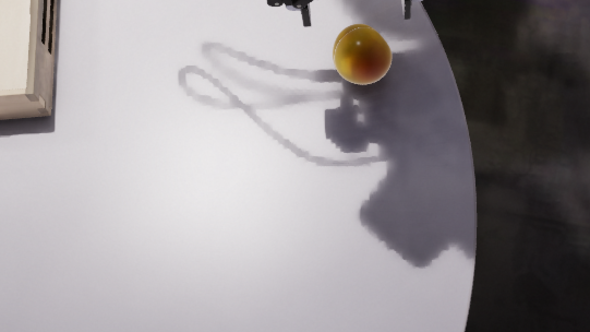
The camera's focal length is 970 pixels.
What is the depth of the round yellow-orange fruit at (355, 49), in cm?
95.4
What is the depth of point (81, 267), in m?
0.89
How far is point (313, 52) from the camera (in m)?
0.98
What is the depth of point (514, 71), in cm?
180.9
